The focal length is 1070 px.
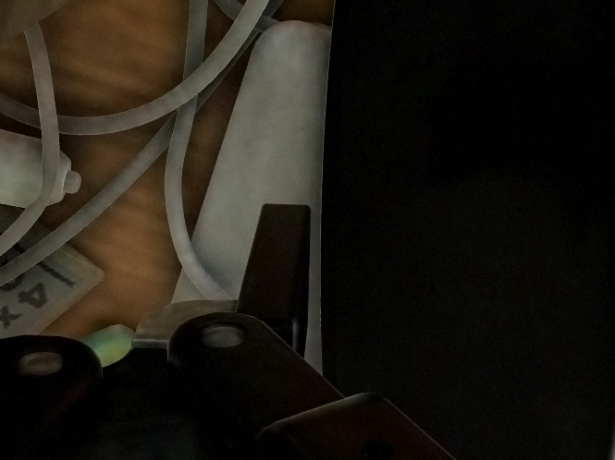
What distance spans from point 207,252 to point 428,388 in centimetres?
5.8

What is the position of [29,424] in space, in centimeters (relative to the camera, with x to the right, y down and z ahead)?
(-2.6, 1.8, 10.3)

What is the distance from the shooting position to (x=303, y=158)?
0.731 ft

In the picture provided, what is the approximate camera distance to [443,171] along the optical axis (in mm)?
193

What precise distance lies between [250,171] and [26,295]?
0.206ft

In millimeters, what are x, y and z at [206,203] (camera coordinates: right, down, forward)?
(-22, -6, 232)

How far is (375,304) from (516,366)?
29 millimetres

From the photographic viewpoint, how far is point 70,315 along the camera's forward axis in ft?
0.841

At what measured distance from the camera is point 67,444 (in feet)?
0.365

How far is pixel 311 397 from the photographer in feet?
0.348

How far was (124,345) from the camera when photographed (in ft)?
0.816

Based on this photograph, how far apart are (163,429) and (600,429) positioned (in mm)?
114

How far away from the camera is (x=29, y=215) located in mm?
229

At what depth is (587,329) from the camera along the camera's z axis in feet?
0.636
